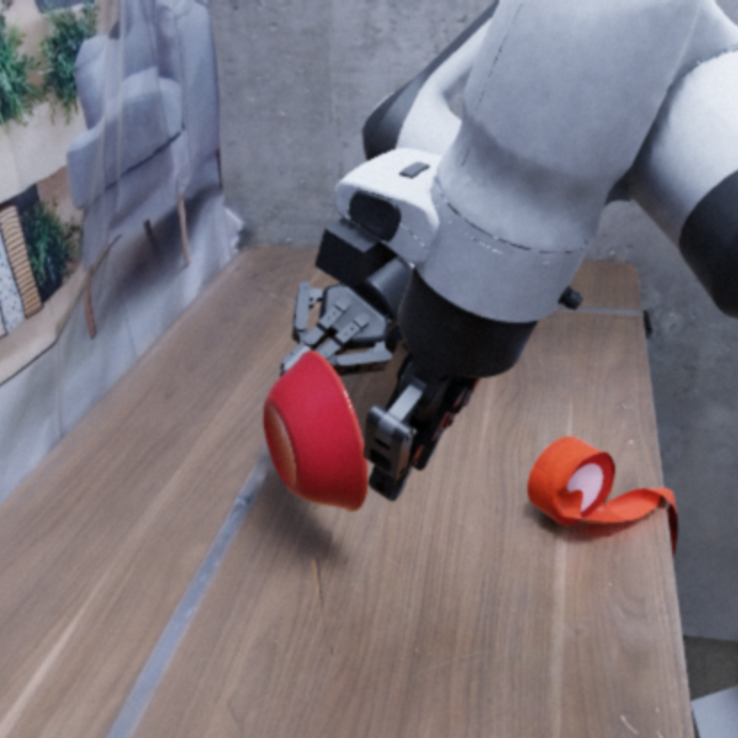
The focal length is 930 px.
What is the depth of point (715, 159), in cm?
41.6
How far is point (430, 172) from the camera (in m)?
0.496
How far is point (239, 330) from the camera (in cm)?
144.1
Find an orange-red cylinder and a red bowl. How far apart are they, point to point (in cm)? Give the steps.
Orange-red cylinder: at (560, 475), depth ≈ 96.0 cm
Red bowl: at (300, 444), depth ≈ 85.2 cm
Offset in the image plane ≈ 25.6 cm
Depth offset = 96.0 - 85.2 = 10.8 cm
Total distance = sqrt(offset in the image plane^2 + depth offset^2) = sqrt(25.6^2 + 10.8^2) = 27.8 cm
